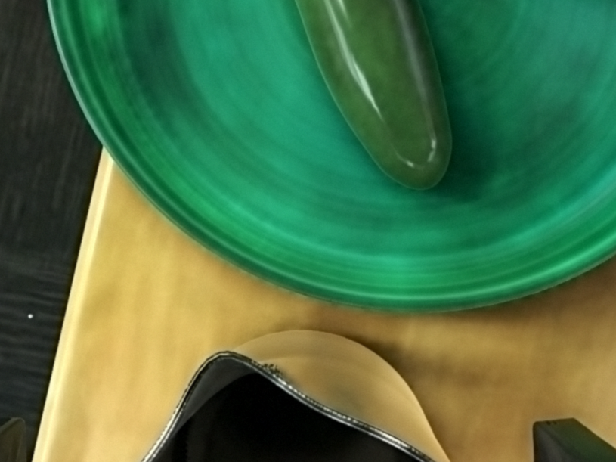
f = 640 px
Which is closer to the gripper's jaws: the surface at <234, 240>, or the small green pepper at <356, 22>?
the surface at <234, 240>
